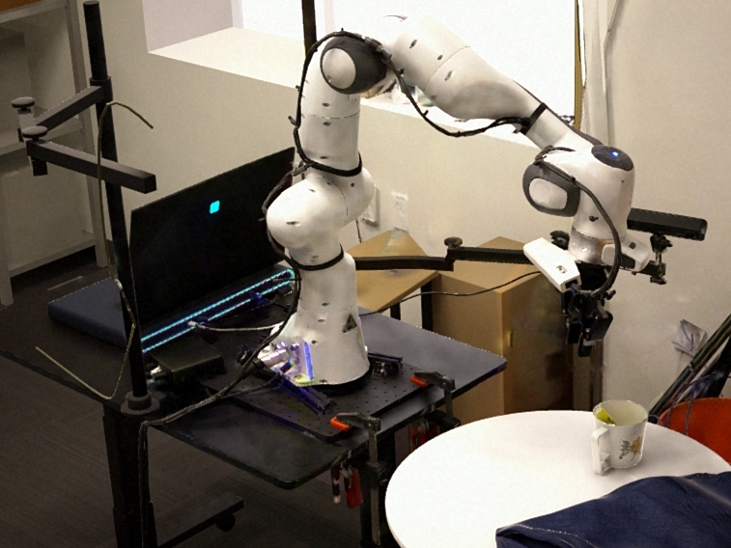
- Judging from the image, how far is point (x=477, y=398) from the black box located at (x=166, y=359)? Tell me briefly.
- I'd say 120 cm.
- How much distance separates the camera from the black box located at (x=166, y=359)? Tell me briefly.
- Around 310 cm.
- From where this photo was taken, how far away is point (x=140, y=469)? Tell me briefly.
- Roughly 298 cm from the viewpoint.
